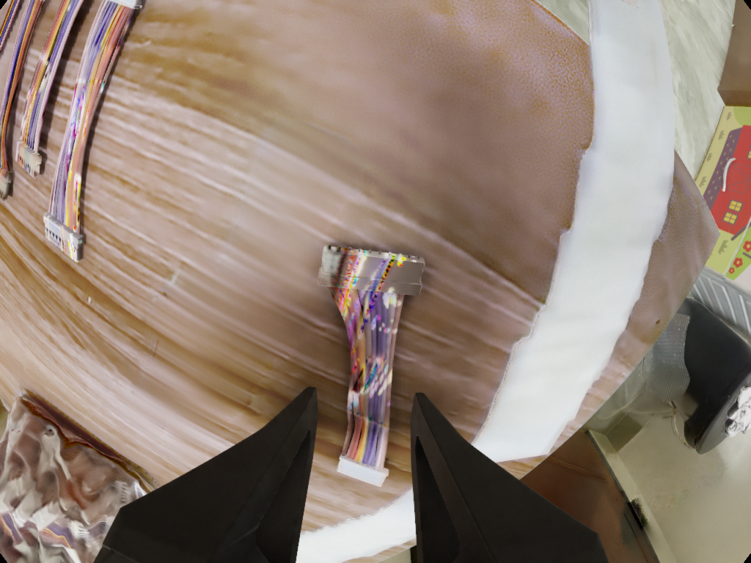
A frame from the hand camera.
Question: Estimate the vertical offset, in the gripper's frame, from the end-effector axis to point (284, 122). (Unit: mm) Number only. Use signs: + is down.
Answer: -89

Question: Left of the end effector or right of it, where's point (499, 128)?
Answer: right

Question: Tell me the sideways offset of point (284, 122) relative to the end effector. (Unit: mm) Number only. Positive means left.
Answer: 22

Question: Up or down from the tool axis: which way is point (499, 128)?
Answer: up

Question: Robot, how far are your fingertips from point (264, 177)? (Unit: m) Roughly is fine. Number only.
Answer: 0.08

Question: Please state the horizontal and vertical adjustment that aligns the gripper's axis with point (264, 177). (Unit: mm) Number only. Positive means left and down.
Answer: [28, -74]

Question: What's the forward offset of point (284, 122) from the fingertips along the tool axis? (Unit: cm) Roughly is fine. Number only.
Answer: 1

